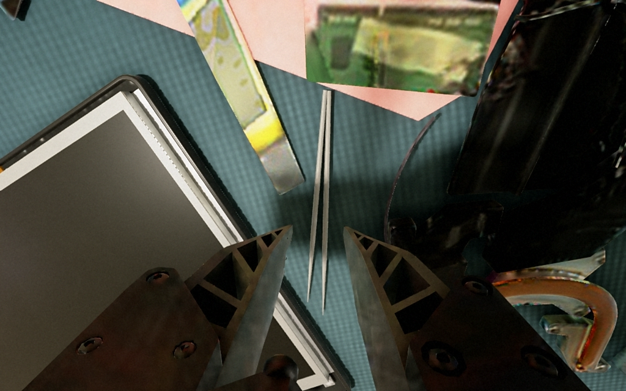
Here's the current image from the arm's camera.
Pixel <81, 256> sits 0.14 metres from the camera.
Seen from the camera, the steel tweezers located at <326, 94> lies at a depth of 0.11 metres.
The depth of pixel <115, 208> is 0.13 metres.
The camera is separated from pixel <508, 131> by 0.11 metres.
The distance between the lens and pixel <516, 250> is 0.12 metres.
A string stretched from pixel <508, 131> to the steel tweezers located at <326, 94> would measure 0.08 metres.
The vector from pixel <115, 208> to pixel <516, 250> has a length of 0.19 metres.
